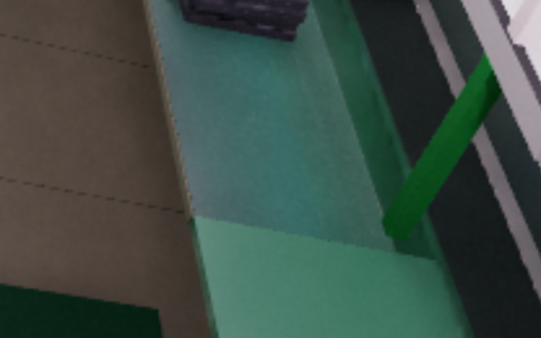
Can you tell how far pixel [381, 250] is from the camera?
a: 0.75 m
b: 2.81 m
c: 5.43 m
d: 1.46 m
b: 2.81 m
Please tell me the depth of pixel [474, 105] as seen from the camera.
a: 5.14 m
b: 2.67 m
b: 2.67 m
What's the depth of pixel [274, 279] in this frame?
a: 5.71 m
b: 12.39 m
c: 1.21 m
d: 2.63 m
d: 2.63 m
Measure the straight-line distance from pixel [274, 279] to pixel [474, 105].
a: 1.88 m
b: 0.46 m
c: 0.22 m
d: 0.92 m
b: 0.46 m
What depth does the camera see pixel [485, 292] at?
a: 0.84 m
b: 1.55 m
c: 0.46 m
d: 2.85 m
d: 2.85 m
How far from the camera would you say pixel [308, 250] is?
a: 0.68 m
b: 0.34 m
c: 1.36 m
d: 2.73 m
d: 2.73 m
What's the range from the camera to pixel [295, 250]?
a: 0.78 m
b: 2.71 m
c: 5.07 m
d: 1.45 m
b: 2.71 m
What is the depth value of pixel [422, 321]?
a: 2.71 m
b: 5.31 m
a: 2.71 m
